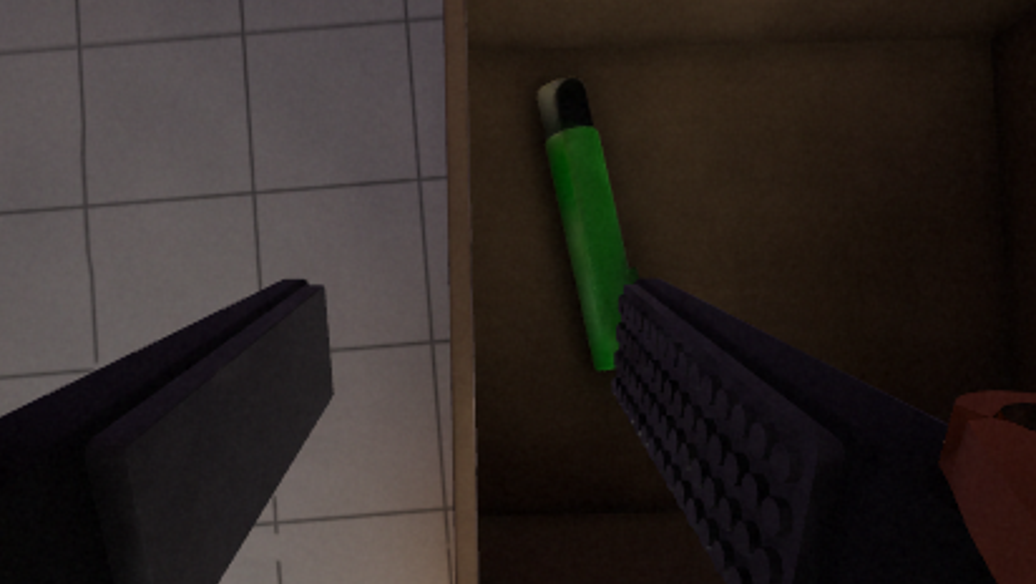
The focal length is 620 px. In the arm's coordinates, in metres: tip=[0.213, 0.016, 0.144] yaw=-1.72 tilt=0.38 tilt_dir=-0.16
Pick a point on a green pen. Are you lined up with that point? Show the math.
Green pen: at (584, 190)
Spot straight below the gripper: (473, 373)
Error right in the picture ≈ 0.042 m
Error up in the picture ≈ 0.067 m
Picture right, in the arm's axes = (cos(yaw), sin(yaw)) = (cos(-1.72), sin(-1.72)) = (-0.149, -0.989)
Picture up, in the arm's axes = (-sin(yaw), cos(yaw)) = (0.989, -0.149)
Move = error right · picture right + error up · picture up = 0.042 · (-0.149, -0.989) + 0.067 · (0.989, -0.149) = (0.060, -0.052) m
New position = tip + move = (0.213, 0.016) + (0.060, -0.052) = (0.273, -0.036) m
Length of the move = √(0.060² + (-0.052)²) = 0.079 m
Lined up (within 0.02 m)? 0.079 ≥ 0.02, so no
